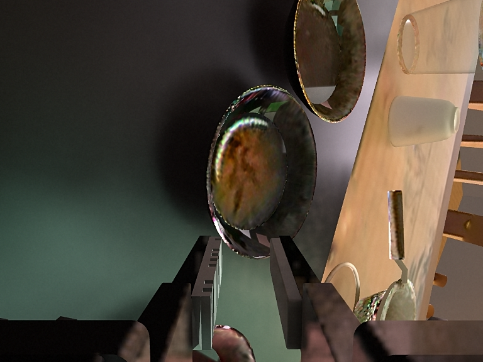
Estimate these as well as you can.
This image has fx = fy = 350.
> Given the gripper's current pointing direction, how far ahead of the fingertips is the black glazed bowl at 260,138? In millimetres, please. Leave out the unit.
73
> What two moves in the plane normal to the approach direction would put the TCP in line with the black glazed bowl at 260,138? In millimetres, please.
right 9 and up 37
> Give the sideways, vertical and forward/back distances from the fingertips to the point at 287,27. In millimetres, please.
right 23, up 94 and forward 81
> From the fingertips, how far forward (along the gripper axis) is the olive brown tea cup at 324,27? In millimetres, please. Leave out the unit.
118
> Should the jaws be shifted right to match up with the olive brown tea cup at 324,27? (yes/no)
Yes
> does the gripper's pointing line pass within 10 mm of the point at 287,208
(yes/no)
No
> what correction lines the end effector up with the tea strainer at 399,303? horizontal and vertical
In millimetres, please.
right 128 and down 99
> which way to nudge the arm for the wire stand at 357,278, left or right
right
